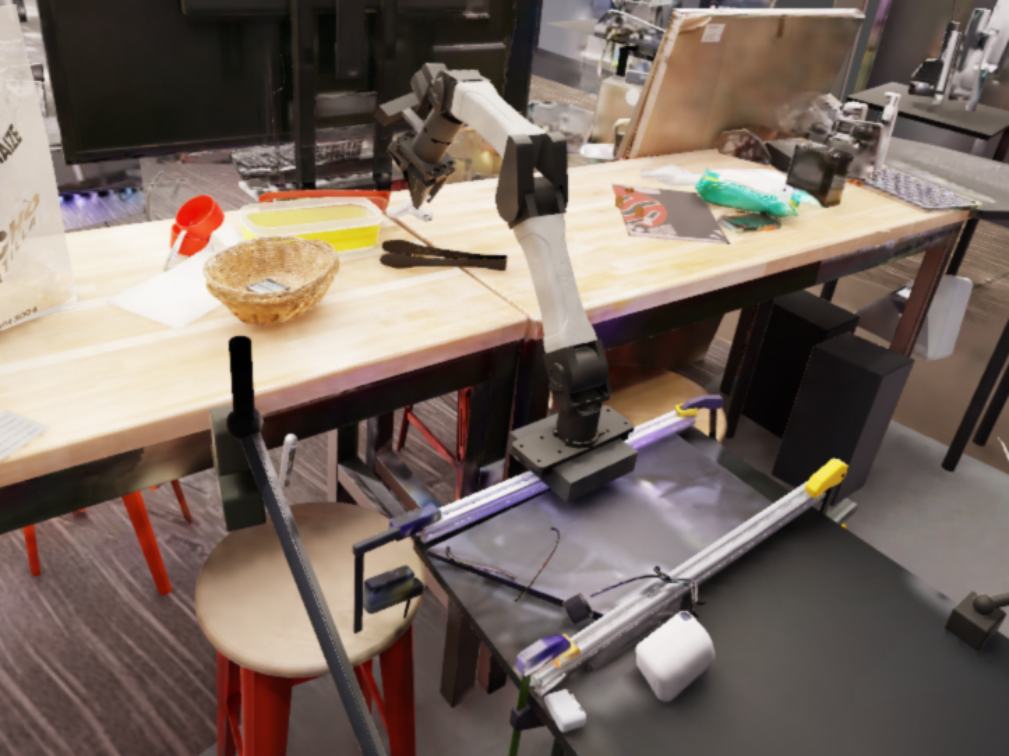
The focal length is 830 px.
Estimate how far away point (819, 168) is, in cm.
202.2
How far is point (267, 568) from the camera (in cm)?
125.1
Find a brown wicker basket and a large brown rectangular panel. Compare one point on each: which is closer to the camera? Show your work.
Brown wicker basket: pixel (304, 275), depth ~ 133.9 cm
Large brown rectangular panel: pixel (805, 57), depth ~ 237.5 cm
Comparison: 133.9 < 237.5
Closer to the camera: brown wicker basket
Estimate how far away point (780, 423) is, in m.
2.825
